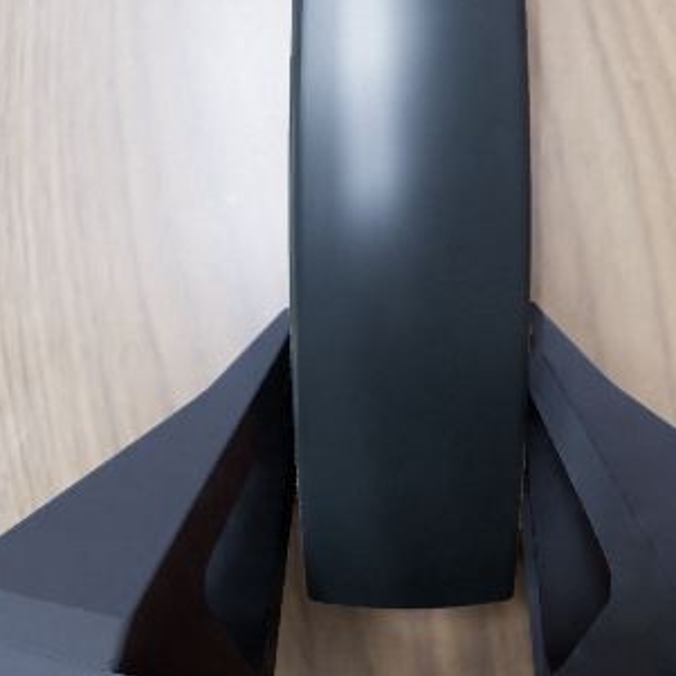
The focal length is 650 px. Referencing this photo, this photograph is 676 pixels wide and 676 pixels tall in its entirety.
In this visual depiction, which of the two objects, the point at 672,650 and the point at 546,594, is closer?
the point at 672,650

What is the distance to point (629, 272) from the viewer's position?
0.12 m

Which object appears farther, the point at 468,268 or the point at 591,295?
the point at 591,295

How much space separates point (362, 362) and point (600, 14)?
9.4 cm

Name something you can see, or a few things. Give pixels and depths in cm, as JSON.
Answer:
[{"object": "black stapler", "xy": [391, 326], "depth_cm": 7.8}]

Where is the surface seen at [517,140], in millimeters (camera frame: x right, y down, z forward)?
(21, -23, 71)

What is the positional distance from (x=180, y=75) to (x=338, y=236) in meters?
0.07

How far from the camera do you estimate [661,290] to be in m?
0.12

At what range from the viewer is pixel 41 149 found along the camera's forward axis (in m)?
0.13

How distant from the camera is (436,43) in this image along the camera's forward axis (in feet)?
0.23

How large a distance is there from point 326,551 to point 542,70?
0.10 m

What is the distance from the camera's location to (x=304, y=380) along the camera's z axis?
82 millimetres

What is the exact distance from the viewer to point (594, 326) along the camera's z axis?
4.84 inches

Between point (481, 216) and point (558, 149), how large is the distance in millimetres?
59

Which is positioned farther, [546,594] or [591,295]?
[591,295]

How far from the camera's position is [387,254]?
7.5cm

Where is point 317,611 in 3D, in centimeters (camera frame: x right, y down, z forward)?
(-0.5, 6.0, 13.5)

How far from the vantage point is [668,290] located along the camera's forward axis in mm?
121
